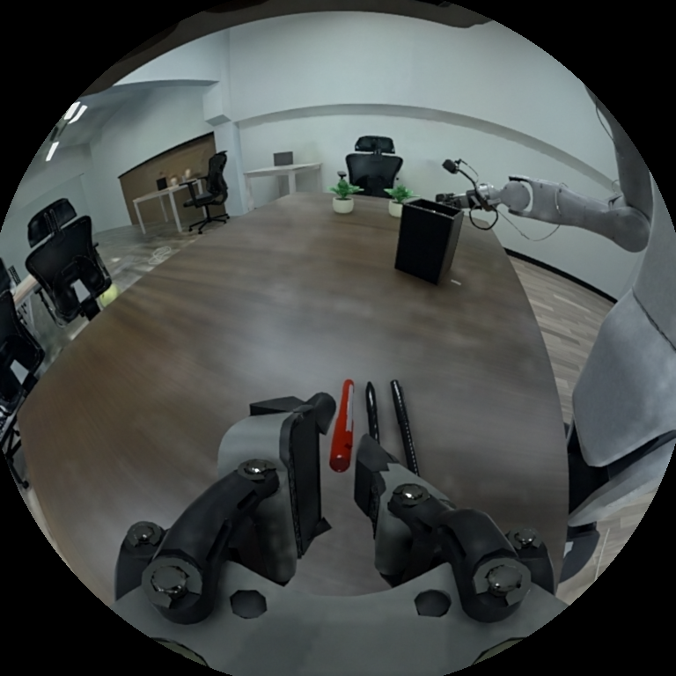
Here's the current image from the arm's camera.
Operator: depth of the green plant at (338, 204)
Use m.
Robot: 0.642 m from the camera.
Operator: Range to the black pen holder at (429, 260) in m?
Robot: The black pen holder at (429, 260) sits about 0.363 m away.
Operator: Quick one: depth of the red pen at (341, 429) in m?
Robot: 0.120 m.
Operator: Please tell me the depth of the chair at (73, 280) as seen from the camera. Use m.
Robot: Somewhere near 0.799 m.
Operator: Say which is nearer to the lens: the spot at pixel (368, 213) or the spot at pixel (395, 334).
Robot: The spot at pixel (395, 334), it seems.
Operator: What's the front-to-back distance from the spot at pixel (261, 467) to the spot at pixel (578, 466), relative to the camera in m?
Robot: Close to 0.285 m.
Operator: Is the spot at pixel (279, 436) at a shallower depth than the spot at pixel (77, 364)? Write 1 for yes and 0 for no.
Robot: 1
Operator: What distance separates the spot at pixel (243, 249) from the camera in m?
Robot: Approximately 0.487 m.
